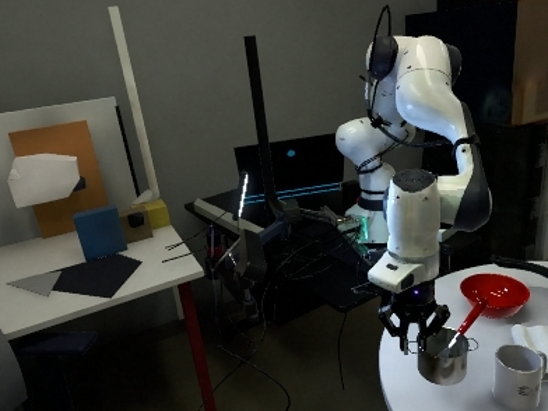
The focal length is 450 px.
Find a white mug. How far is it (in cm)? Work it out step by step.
Location: (509, 358)
Edges: (509, 409), (524, 345)
Apparent span = sqrt((524 - 509)^2 + (409 - 345)^2) = 66 px
Actual span ≈ 12.4 cm
Depth = focal length * actual span / apparent span = 450 * 12.4 / 66 = 84.5 cm
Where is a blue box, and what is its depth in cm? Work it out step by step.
Location: (98, 234)
Edges: (94, 209), (106, 255)
Apparent span = sqrt((106 - 94)^2 + (255 - 209)^2) = 48 px
Actual span ≈ 18.0 cm
Depth = focal length * actual span / apparent span = 450 * 18.0 / 48 = 168.8 cm
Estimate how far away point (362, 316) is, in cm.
240.8
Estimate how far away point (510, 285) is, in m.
1.18
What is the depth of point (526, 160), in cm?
225.1
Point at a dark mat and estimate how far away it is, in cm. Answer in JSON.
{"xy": [118, 267], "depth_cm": 158.3}
